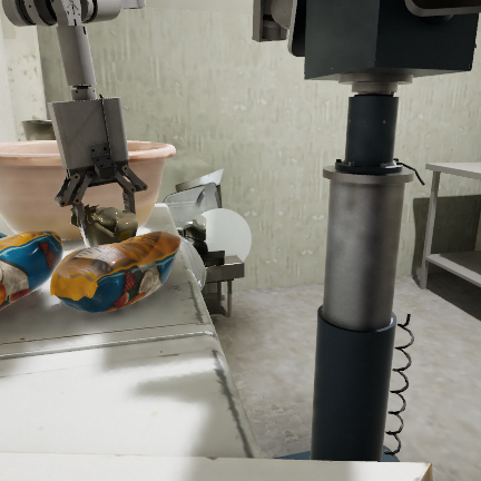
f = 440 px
- The food packet at x=109, y=285: how wide? Measure in cm.
- Around 8.1 cm.
- How long is the food packet at x=109, y=285 at its longest point? Measure in cm.
- Around 16.5 cm.
